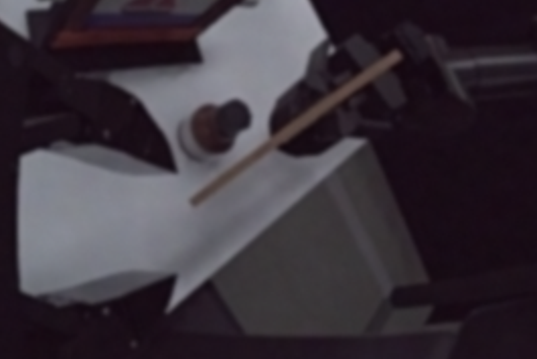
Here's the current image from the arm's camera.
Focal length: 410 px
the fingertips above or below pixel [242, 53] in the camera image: Below
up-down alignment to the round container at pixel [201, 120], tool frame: Up: 9 cm
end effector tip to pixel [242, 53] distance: 36 cm
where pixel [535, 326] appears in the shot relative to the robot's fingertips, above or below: Below
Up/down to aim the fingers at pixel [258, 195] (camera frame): Up
